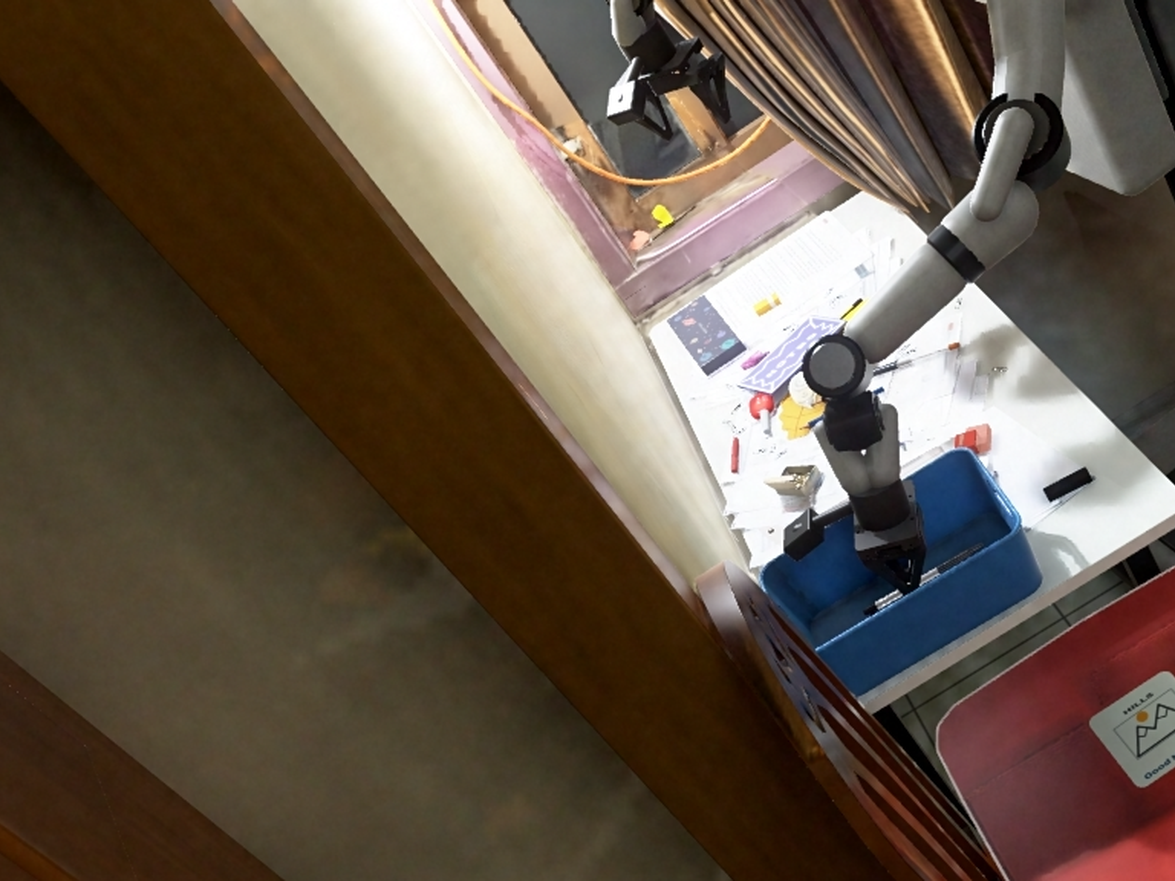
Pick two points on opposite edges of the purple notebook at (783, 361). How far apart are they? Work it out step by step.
Actual size: about 15.7 cm
Endpoints: (753, 391), (829, 317)
Size in pixels = sqrt((829 - 753)^2 + (391 - 317)^2) = 106 px
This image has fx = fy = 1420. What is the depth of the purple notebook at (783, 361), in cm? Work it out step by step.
Distance = focal length * actual size / size in pixels = 1420 * 15.7 / 106 = 210.3 cm
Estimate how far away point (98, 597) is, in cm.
161.6
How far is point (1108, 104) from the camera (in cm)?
167.4
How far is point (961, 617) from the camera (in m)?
1.458
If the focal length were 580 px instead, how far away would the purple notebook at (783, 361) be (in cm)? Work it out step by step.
Distance = focal length * actual size / size in pixels = 580 * 15.7 / 106 = 85.9 cm
